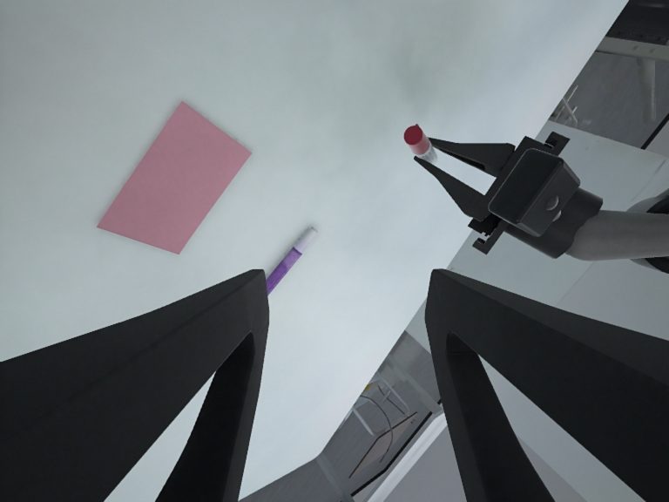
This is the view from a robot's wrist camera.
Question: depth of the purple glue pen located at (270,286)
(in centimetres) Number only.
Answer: 41.9

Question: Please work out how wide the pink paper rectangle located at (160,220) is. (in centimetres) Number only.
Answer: 7.3

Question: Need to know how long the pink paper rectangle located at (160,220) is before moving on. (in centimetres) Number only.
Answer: 12.3

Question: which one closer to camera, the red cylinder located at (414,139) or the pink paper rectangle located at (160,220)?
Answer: red cylinder

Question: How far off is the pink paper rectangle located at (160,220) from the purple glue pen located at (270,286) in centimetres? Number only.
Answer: 16.1

